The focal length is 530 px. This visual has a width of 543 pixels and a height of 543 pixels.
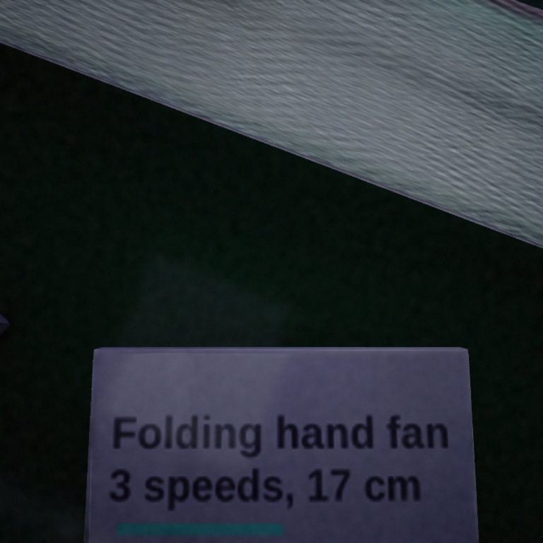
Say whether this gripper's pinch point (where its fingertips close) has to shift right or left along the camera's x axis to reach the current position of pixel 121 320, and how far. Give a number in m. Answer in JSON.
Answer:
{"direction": "left", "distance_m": 0.049}

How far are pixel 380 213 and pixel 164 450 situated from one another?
0.112m

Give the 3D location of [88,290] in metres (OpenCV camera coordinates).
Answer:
(-0.062, 0.006, 0.180)

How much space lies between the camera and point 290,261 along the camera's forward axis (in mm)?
183

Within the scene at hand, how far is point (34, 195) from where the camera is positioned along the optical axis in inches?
7.29

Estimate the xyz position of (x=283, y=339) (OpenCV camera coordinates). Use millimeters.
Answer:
(4, 23, 179)

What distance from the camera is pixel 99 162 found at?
187 millimetres

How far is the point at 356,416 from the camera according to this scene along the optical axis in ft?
0.361

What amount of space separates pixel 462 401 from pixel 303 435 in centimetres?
3.4

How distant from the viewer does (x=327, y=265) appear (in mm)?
183

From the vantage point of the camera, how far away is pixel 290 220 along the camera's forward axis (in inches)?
7.28

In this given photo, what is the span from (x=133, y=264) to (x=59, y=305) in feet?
0.092

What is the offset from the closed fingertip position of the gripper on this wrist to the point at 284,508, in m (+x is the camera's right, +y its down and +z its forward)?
(0.004, -0.007, 0.008)

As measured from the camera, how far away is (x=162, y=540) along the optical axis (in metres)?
0.106

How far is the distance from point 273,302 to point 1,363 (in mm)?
92

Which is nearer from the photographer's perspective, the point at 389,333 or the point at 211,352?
the point at 211,352

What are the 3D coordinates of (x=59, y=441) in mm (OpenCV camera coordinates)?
(-69, 55, 173)

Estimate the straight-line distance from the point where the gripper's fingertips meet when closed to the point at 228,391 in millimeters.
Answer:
33

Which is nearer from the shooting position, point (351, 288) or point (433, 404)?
point (433, 404)

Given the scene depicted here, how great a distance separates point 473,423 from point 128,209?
0.447 ft

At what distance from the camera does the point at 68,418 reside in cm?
17.4

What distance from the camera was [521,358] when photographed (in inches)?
7.04

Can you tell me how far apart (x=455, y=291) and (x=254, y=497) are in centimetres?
10.7

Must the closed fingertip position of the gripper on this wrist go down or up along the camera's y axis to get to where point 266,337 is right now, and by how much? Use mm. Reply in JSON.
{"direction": "up", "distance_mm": 33}

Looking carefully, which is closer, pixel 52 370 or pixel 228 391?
pixel 228 391
